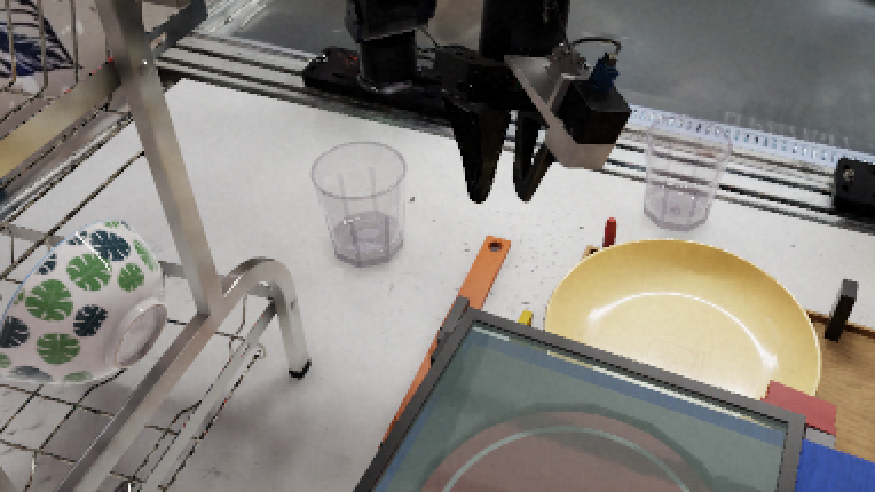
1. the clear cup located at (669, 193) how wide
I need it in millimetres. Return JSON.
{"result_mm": 70}
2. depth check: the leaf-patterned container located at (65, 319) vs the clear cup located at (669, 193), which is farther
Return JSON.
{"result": "clear cup"}
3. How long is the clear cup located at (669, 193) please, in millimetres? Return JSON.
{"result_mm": 114}
